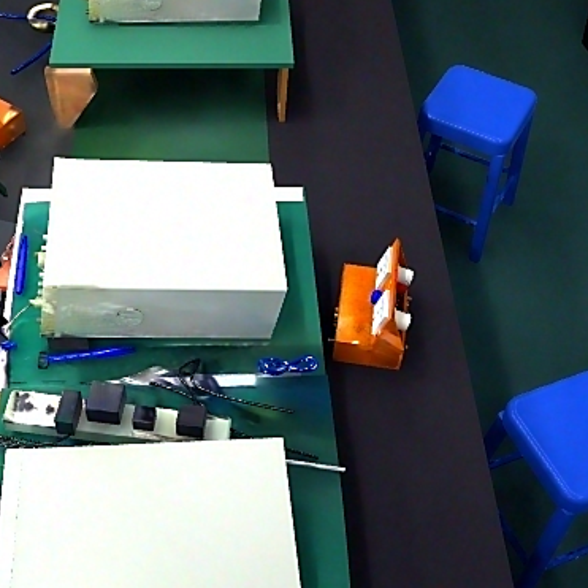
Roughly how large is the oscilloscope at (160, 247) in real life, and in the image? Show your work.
Real size ≈ 41.1 cm
Endpoints: (41, 247), (281, 249)
Apparent size = sqrt((281 - 41)^2 + (249 - 247)^2) = 240 px
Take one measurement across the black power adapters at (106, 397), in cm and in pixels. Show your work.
Real size ≈ 6.6 cm
Endpoints: (103, 422), (109, 382)
Apparent size = sqrt((109 - 103)^2 + (422 - 382)^2) = 40 px
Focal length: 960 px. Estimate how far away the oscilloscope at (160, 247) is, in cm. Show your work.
Distance from the camera = focal length * real size / apparent size = 960 * 41.1 / 240 = 164.4 cm
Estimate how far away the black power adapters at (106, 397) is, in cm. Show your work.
Distance from the camera = focal length * real size / apparent size = 960 * 6.6 / 40 = 158.4 cm
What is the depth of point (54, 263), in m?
1.594
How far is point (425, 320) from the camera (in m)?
1.964
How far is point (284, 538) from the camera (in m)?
1.298
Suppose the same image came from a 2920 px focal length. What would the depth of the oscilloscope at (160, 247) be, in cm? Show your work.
Distance from the camera = focal length * real size / apparent size = 2920 * 41.1 / 240 = 500.1 cm
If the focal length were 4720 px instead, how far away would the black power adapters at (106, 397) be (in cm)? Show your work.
Distance from the camera = focal length * real size / apparent size = 4720 * 6.6 / 40 = 778.8 cm
